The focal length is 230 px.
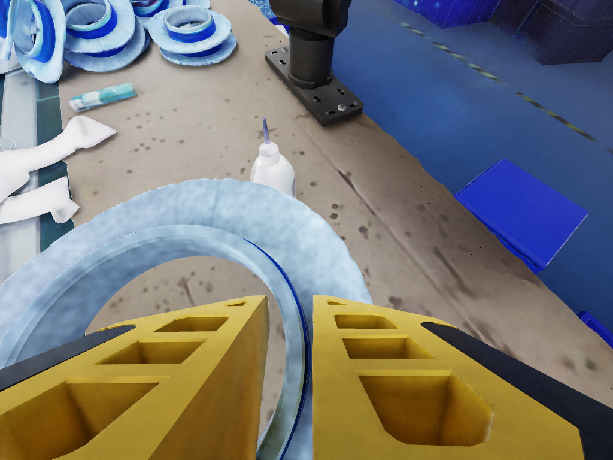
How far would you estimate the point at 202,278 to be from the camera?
0.218m

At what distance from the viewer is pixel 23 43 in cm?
34.5

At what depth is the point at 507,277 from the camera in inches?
8.97

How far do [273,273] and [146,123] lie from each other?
14.38 inches

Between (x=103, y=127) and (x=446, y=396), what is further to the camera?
(x=103, y=127)

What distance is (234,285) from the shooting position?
216 mm

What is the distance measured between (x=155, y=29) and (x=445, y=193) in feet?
1.691

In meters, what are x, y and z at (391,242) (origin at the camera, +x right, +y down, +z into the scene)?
(0.090, 0.014, 0.242)

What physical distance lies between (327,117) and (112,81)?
0.350m

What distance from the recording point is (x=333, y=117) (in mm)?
309

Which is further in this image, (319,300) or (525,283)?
(525,283)

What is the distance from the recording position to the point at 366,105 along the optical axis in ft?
5.418

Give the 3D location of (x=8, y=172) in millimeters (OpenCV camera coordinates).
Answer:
(-338, -65, 259)

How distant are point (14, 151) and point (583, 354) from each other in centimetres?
62.5

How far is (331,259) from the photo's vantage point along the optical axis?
90 millimetres

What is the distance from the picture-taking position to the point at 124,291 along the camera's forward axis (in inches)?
8.26

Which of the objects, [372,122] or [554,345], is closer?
[554,345]
